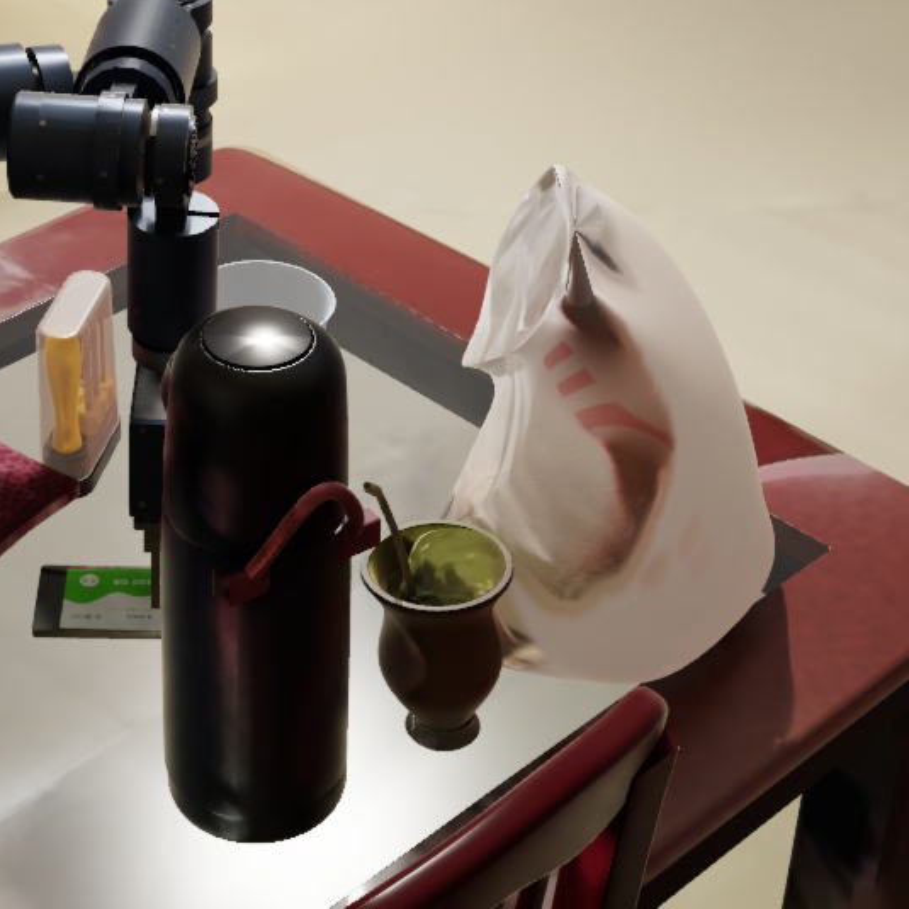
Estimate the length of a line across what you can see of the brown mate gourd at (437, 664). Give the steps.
Physical size ≈ 15.2 cm
Edge pixels: (437, 520), (437, 750)
Size in pixels = 750 - 520 = 230 px
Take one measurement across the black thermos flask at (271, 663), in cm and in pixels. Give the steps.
Physical size ≈ 11.3 cm
Edge pixels: (161, 663), (350, 663)
Size in pixels = 350 - 161 = 189 px
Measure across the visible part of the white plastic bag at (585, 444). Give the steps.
Physical size ≈ 30.9 cm
Edge pixels: (499, 242), (681, 669)
Size in pixels = √((681 - 499)² + (669 - 242)²) = 464 px
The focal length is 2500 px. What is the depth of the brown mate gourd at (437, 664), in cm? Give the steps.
Distance from the camera = focal length × physical size / size in pixels = 2500 × 15.2 / 230 = 165.2 cm
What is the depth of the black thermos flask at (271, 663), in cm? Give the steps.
Distance from the camera = focal length × physical size / size in pixels = 2500 × 11.3 / 189 = 149.5 cm
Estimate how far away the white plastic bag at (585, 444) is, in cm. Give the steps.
Distance from the camera = focal length × physical size / size in pixels = 2500 × 30.9 / 464 = 166.5 cm
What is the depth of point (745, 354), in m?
3.410
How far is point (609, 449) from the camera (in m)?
1.579
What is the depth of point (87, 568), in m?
1.748
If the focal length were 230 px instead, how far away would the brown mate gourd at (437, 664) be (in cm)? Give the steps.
Distance from the camera = focal length × physical size / size in pixels = 230 × 15.2 / 230 = 15.2 cm
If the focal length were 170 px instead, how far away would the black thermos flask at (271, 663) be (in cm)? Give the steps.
Distance from the camera = focal length × physical size / size in pixels = 170 × 11.3 / 189 = 10.2 cm
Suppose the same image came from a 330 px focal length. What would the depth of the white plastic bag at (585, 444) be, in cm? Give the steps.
Distance from the camera = focal length × physical size / size in pixels = 330 × 30.9 / 464 = 22.0 cm
